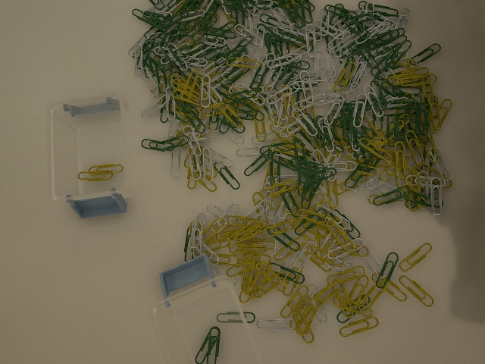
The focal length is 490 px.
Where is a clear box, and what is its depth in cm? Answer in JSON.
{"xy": [79, 130], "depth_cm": 41.3}
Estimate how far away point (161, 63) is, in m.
0.416
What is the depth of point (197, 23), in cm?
42.0
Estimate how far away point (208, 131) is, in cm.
39.8
